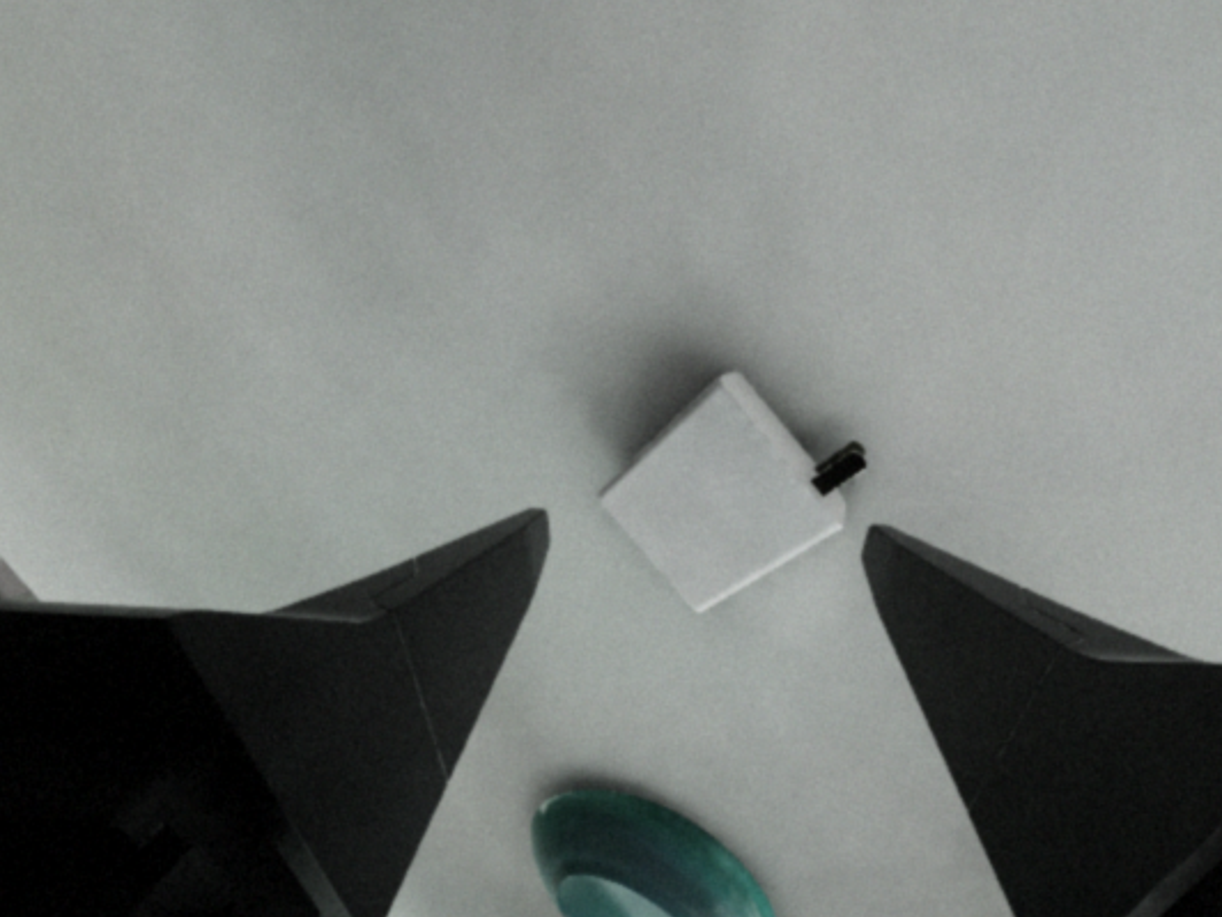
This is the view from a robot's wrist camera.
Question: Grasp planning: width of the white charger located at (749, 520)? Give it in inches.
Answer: 2.6 in.

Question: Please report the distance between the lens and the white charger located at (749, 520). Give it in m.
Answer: 0.138 m.

